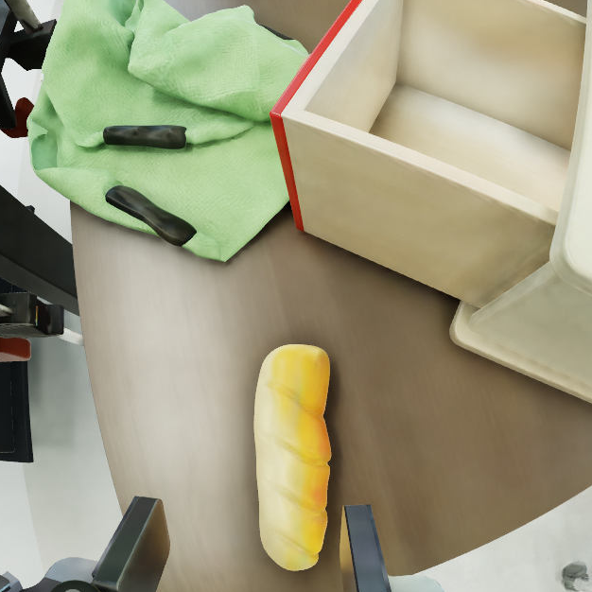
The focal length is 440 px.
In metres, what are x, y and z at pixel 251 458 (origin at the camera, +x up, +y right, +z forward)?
(-0.074, -0.020, 0.192)

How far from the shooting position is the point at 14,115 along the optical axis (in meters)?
0.418

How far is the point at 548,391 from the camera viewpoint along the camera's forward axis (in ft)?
0.635

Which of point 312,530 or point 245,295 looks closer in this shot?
point 312,530

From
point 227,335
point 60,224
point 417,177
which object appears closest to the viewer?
point 417,177

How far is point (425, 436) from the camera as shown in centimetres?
19.2

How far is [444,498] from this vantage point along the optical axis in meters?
0.184

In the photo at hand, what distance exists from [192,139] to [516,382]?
21.0 cm

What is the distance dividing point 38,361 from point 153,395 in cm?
91.6

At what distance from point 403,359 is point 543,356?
0.214 ft

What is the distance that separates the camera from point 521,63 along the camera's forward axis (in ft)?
0.568

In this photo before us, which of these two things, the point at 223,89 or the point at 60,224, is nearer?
the point at 223,89

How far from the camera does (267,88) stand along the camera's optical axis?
0.217 m

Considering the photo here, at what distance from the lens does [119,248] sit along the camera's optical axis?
21.9 centimetres

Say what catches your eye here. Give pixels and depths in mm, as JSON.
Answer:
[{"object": "green cloth", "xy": [146, 144], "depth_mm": 222}, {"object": "yellow bread roll", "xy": [281, 415], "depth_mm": 171}]

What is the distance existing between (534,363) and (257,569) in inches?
6.27

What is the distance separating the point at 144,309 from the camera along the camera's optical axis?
0.210m

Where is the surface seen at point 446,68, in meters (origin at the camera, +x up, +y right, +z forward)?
(0.118, 0.081, 0.202)
